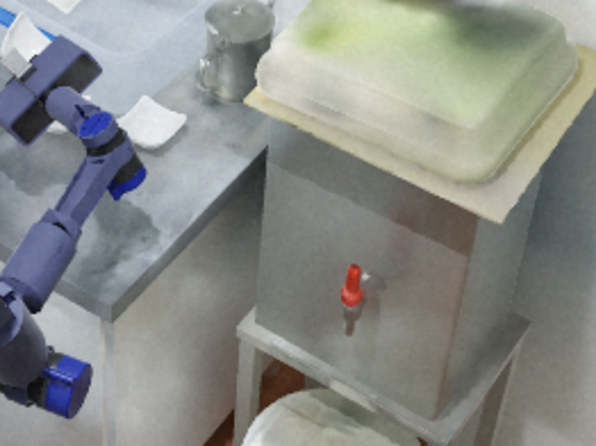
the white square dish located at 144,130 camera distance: 2.29 m.
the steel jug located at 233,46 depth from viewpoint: 2.27 m.
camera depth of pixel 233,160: 2.27 m.
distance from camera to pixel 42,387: 1.68 m.
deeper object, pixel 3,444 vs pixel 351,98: Pixel 3,444.
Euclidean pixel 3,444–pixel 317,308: 0.61 m.
